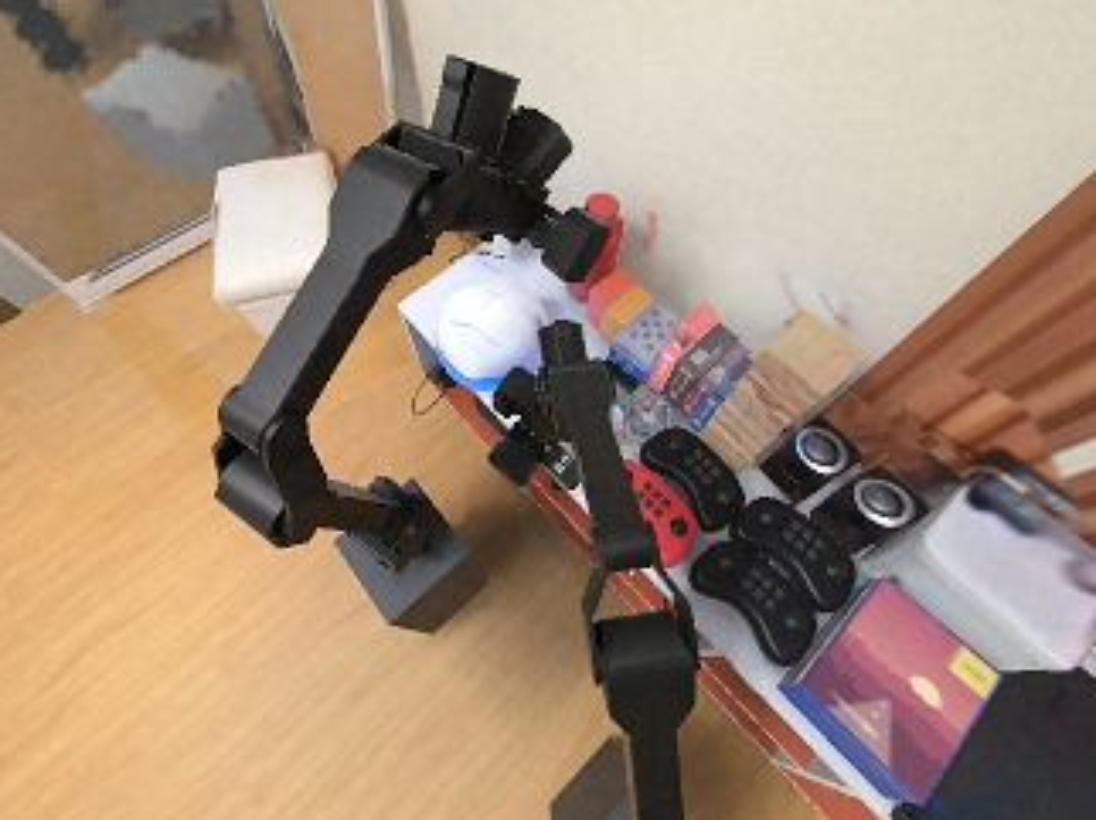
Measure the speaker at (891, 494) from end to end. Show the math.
Real span ~ 16.4 cm
Opposite edges: (832, 537), (939, 461)
Span in pixels = sqrt((939 - 832)**2 + (537 - 461)**2) = 131 px
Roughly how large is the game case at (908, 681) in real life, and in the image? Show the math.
Real span ~ 17.0 cm
Opposite edges: (857, 745), (951, 629)
Span in pixels = sqrt((951 - 857)**2 + (745 - 629)**2) = 149 px
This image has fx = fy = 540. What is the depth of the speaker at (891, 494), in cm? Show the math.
Depth = focal length * real span / span in pixels = 540 * 16.4 / 131 = 67.6 cm
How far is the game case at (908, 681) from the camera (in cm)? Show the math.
Depth = focal length * real span / span in pixels = 540 * 17.0 / 149 = 61.6 cm
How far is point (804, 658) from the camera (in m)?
0.643
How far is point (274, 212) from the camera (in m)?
1.244
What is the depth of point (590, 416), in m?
0.535
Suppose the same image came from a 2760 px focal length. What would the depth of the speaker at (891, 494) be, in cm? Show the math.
Depth = focal length * real span / span in pixels = 2760 * 16.4 / 131 = 345.5 cm
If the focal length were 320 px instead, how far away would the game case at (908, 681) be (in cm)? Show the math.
Depth = focal length * real span / span in pixels = 320 * 17.0 / 149 = 36.5 cm
